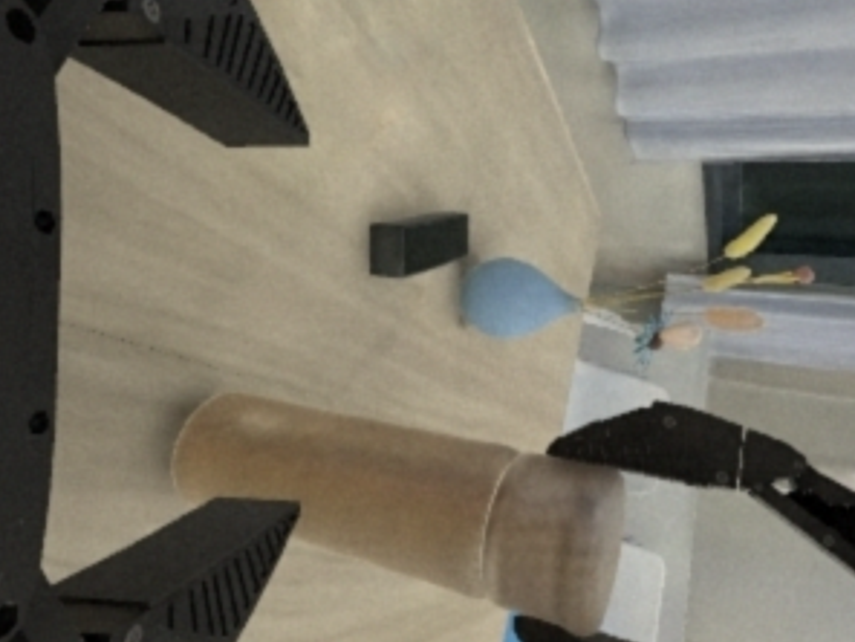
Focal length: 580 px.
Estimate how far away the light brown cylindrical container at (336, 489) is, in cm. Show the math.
Real span ≈ 6.0 cm
Endpoints: (323, 549), (354, 416)
Span in the image = √((354 − 323)² + (549 − 416)²) = 137 px
Depth = focal length × real span ÷ span in the image = 580 × 6.0 ÷ 137 = 25.4 cm
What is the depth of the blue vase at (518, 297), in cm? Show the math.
Real span ≈ 11.7 cm
Endpoints: (459, 297), (574, 297)
Span in the image = 574 − 459 = 115 px
Depth = focal length × real span ÷ span in the image = 580 × 11.7 ÷ 115 = 59.0 cm
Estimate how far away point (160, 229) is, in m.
0.30
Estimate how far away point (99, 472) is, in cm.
28.4
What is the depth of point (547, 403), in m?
0.95
